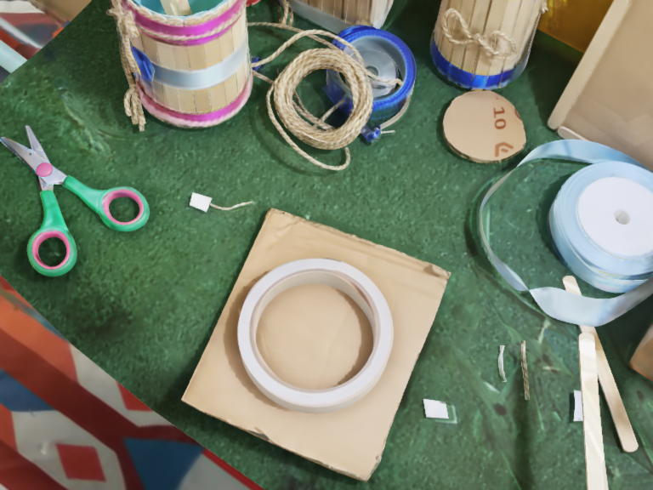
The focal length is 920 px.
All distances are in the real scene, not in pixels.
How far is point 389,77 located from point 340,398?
0.249 metres

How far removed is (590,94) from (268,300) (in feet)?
0.873

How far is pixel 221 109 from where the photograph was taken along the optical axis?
64.3cm

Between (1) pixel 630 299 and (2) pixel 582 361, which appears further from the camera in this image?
(1) pixel 630 299

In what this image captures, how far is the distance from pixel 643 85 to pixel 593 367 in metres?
0.206

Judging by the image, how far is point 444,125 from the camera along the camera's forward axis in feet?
2.164

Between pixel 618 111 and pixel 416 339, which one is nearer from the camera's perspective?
pixel 416 339

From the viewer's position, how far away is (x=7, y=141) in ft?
2.130

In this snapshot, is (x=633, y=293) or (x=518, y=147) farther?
(x=518, y=147)

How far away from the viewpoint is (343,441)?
0.564 m

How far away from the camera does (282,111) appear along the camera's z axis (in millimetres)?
645

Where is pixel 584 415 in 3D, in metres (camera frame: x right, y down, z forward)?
(0.145, 0.096, 0.516)

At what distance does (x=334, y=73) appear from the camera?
0.660m

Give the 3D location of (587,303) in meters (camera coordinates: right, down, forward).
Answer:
(0.169, 0.038, 0.596)

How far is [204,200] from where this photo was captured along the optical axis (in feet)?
2.080

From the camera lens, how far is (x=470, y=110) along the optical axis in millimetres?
666

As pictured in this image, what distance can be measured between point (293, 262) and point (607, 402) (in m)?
0.219
